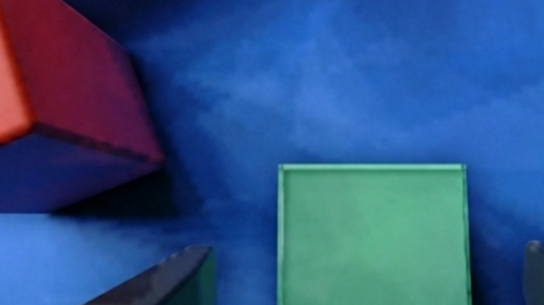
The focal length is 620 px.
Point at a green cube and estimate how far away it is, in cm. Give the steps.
Location: (396, 255)
Opposite edges: (278, 263), (469, 263)
Apparent size = 469 - 278 = 191 px
Real size ≈ 3.2 cm
Distance from the camera = focal length · real size / apparent size = 620 · 3.2 / 191 = 10.4 cm
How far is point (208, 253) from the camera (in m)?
0.101
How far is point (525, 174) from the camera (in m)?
0.131
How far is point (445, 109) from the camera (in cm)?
13.4
